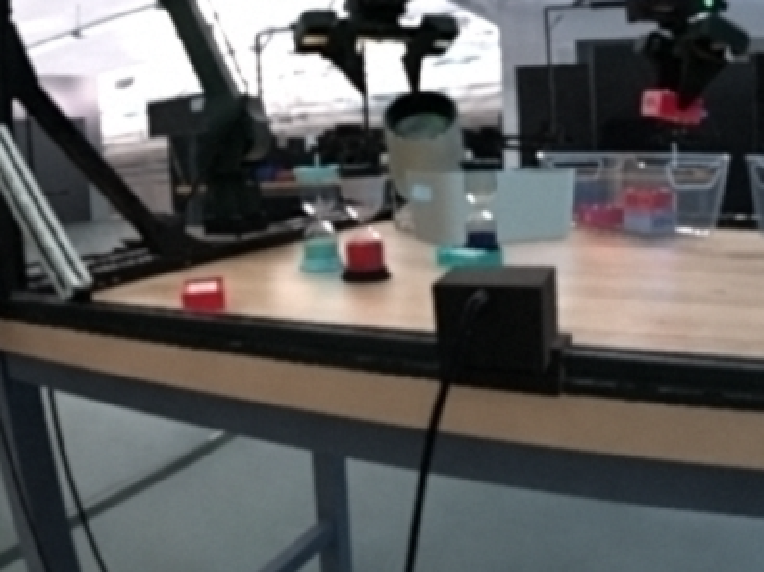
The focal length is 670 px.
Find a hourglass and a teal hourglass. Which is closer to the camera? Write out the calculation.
Hourglass: pixel (358, 183), depth ≈ 57.0 cm
Teal hourglass: pixel (328, 249), depth ≈ 65.6 cm
Depths: 57.0 < 65.6
Closer to the camera: hourglass
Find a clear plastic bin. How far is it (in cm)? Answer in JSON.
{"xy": [668, 193], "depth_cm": 71.9}
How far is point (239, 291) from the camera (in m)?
0.585
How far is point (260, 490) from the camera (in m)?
1.807
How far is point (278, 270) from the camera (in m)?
0.688
